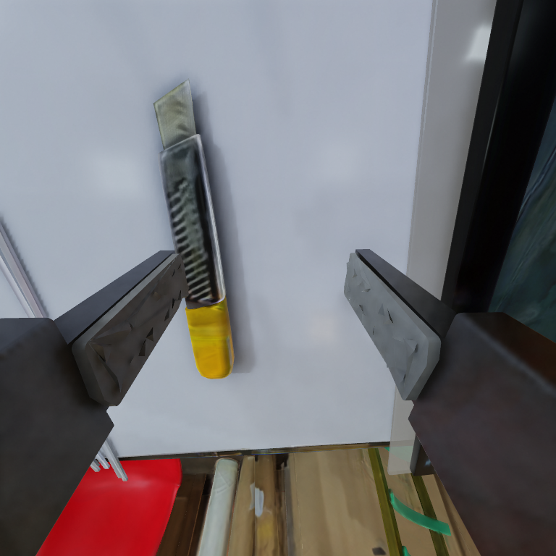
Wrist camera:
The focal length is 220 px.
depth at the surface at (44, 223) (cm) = 13.2
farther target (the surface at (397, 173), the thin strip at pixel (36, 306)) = thin strip at pixel (36, 306)
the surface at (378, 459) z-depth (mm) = 740
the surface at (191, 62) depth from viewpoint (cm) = 10.2
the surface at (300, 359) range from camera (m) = 0.186
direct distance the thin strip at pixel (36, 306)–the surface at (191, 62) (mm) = 184
